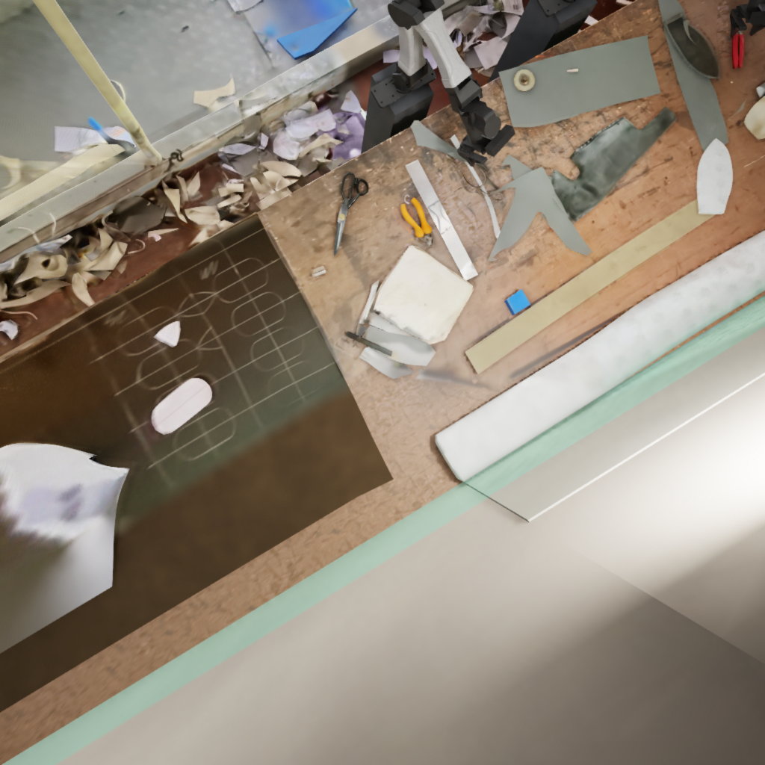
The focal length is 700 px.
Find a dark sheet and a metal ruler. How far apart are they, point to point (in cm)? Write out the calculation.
Dark sheet: pixel (196, 500), depth ≈ 205.1 cm
Metal ruler: pixel (425, 196), depth ≈ 213.3 cm
Difference across the image ≈ 112.8 cm
Depth difference = 213.3 - 205.1 = 8.2 cm
Straight-line distance = √(difference across the image² + depth difference²) = √(112.8² + 8.2²) = 113.1 cm
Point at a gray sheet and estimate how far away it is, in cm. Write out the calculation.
Pixel: (547, 100)
Edges: (506, 101), (653, 64)
Span in pixels = √((653 - 506)² + (101 - 64)²) = 152 px
Real span ≈ 48.8 cm
Distance = focal length · real span / span in pixels = 700 · 48.8 / 152 = 224.7 cm
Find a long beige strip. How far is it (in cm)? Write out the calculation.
Pixel: (647, 242)
Edges: (471, 363), (698, 210)
Span in pixels = √((698 - 471)² + (363 - 210)²) = 274 px
Real span ≈ 87.1 cm
Distance = focal length · real span / span in pixels = 700 · 87.1 / 274 = 222.5 cm
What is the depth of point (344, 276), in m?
2.11
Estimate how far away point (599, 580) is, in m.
1.01
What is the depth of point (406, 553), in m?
1.72
